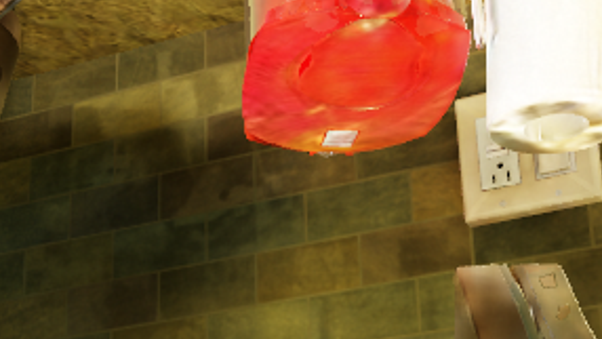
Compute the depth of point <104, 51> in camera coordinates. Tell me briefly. The z-distance from the camera to point <104, 51> is 131.8 centimetres.
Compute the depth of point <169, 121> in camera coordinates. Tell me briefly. The z-distance from the camera to point <169, 121> is 126.4 centimetres.
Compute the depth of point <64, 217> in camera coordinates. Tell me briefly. The z-distance from the camera to point <64, 217> is 127.8 centimetres.
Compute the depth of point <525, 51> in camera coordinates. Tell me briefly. The z-distance from the camera to point <525, 51> is 81.1 centimetres.
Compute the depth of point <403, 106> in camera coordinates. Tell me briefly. The z-distance from the camera to point <403, 106> is 85.8 centimetres.
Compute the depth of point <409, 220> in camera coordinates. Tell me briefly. The z-distance from the camera to point <409, 220> is 111.7 centimetres.
